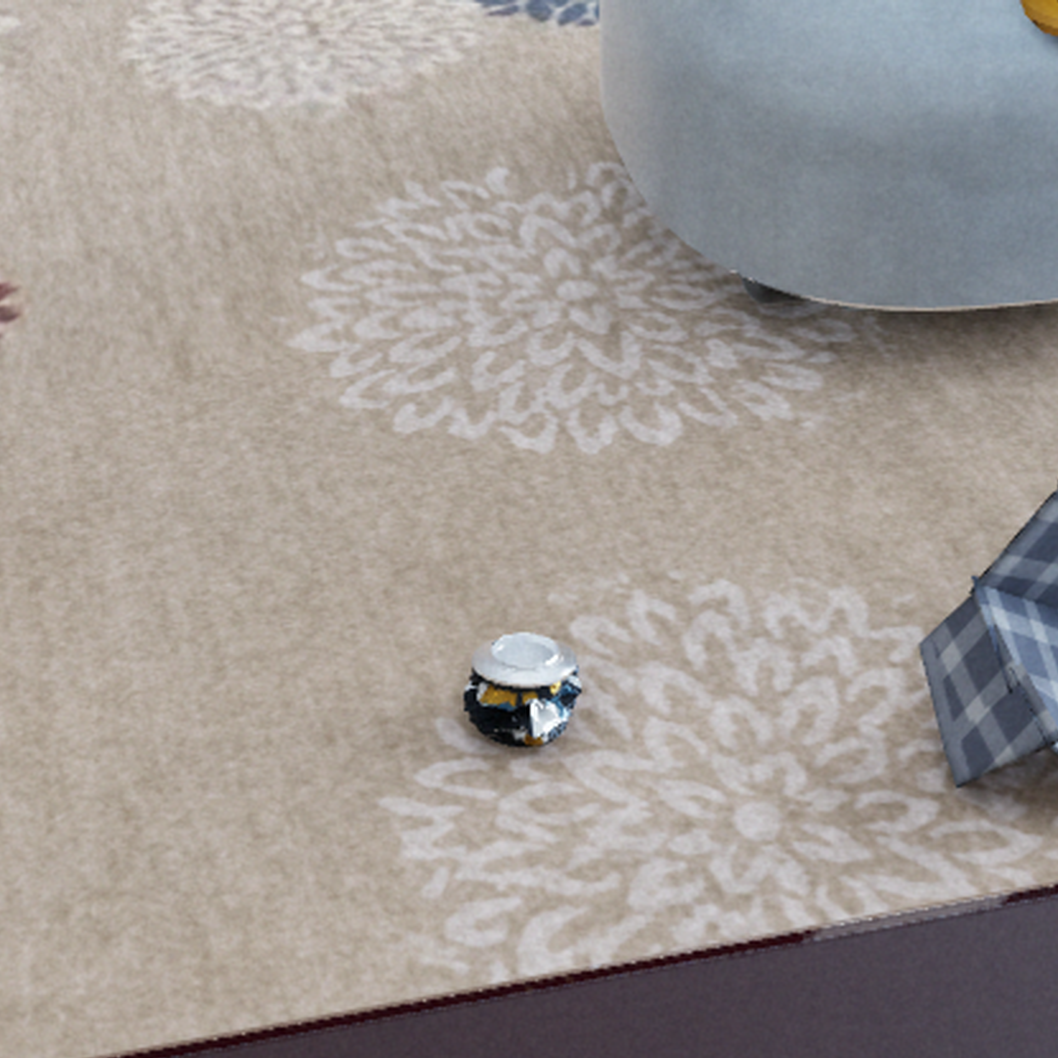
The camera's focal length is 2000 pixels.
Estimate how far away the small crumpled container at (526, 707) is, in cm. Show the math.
Real span ≈ 6.9 cm
Opposite edges: (509, 746), (535, 634)
Span in pixels = √((535 − 509)² + (746 − 634)²) = 115 px
Depth = focal length × real span / span in pixels = 2000 × 6.9 / 115 = 120.0 cm
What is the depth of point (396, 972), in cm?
108.5
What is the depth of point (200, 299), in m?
1.61
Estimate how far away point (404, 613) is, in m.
1.31
